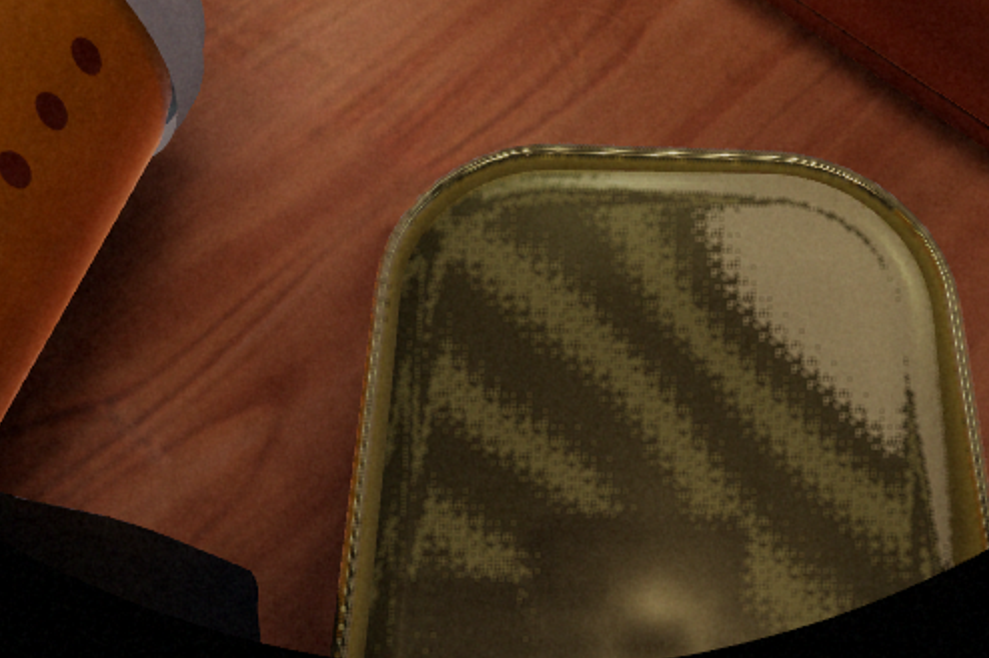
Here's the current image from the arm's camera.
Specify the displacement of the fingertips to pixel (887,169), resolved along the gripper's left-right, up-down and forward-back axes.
Right: 0.048 metres, up: 0.020 metres, forward: 0.072 metres.
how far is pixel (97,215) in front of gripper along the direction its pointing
0.035 metres.
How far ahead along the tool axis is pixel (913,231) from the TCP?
0.007 metres.
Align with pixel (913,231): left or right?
Right.
